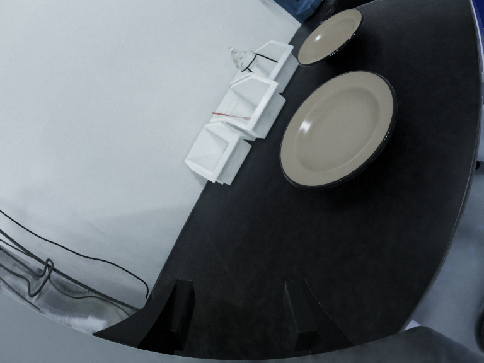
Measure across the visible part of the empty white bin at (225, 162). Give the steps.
Actual span ≈ 15.8 cm
Edge pixels: (204, 177), (232, 128)
Apparent span = sqrt((232 - 204)^2 + (177 - 128)^2) = 56 px
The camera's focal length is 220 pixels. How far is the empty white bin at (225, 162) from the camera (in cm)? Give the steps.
Depth = focal length * actual span / apparent span = 220 * 15.8 / 56 = 62.1 cm
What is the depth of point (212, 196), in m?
0.722
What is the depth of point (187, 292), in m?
0.118
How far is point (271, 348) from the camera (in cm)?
26.7
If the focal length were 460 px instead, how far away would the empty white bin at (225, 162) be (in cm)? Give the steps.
Depth = focal length * actual span / apparent span = 460 * 15.8 / 56 = 129.8 cm
